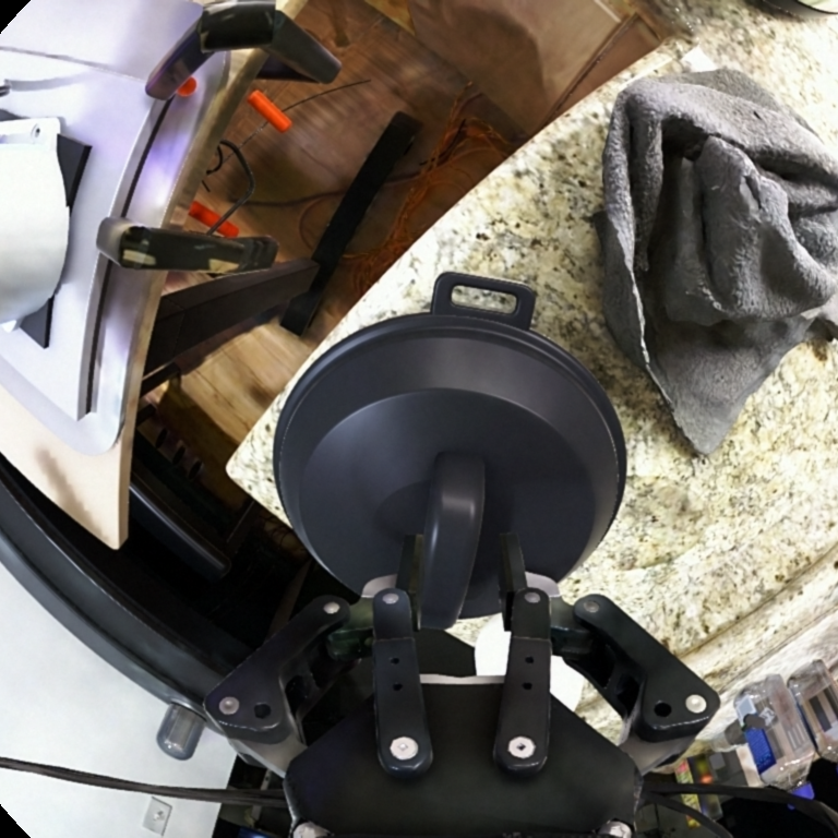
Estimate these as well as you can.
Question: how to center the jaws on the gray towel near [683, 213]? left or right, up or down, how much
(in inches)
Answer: right 5.0, up 6.3

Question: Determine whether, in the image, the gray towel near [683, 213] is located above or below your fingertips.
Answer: Above.

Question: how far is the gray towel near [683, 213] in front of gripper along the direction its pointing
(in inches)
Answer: 2.9

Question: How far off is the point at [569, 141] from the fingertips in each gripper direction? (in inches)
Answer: right 3.0, up 8.6, forward 5.3

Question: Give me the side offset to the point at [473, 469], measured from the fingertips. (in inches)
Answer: right 0.3

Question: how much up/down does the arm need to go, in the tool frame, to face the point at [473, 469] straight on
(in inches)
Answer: up 0.3

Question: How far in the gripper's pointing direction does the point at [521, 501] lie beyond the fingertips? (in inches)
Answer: 3.3

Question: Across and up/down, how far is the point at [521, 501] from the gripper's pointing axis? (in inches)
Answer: right 1.5, down 0.8

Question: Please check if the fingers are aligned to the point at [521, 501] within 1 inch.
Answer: No.

